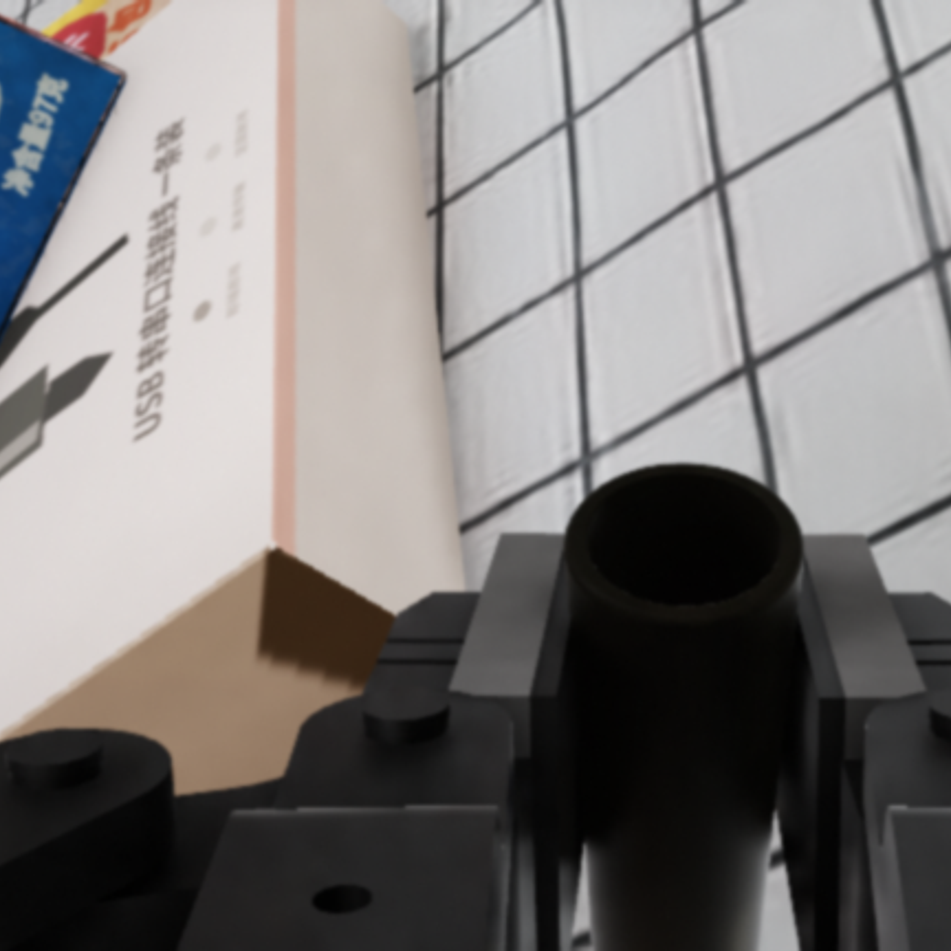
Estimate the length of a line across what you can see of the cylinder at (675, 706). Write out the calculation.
Real size: about 1.4 cm
Edges: (576, 706), (785, 706)
Size in the image = 785 - 576 = 209 px
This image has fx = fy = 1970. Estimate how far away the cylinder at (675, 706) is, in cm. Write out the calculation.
Distance = focal length * real size / size in the image = 1970 * 1.4 / 209 = 13.2 cm
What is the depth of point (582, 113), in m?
0.420
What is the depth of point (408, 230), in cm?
42.5
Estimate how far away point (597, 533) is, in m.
0.134
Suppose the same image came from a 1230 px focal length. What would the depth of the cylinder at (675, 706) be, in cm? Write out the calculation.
Distance = focal length * real size / size in the image = 1230 * 1.4 / 209 = 8.2 cm
